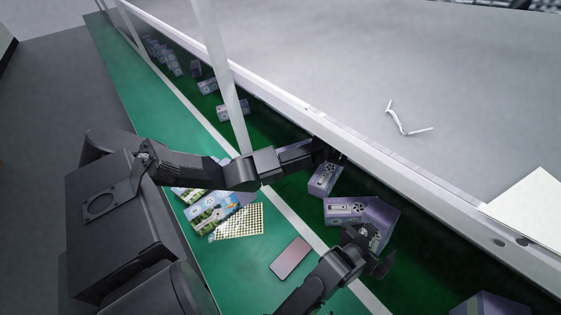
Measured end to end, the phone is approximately 14.7 centimeters.
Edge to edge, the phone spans 6.9 centimeters.
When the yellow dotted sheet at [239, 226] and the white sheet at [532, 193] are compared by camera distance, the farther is the yellow dotted sheet.
